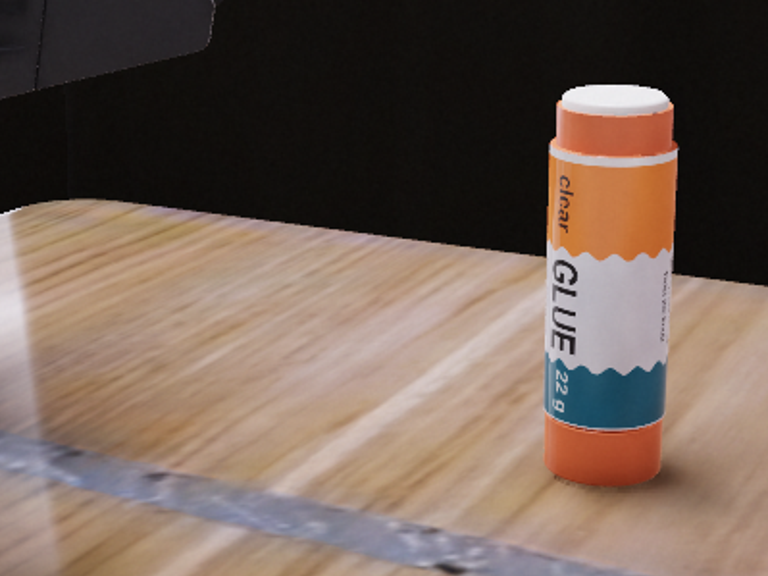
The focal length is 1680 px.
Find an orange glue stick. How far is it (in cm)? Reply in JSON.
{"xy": [584, 401], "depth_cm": 38.1}
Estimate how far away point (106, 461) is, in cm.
40.6
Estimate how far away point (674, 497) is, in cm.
38.1
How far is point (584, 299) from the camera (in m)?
0.38
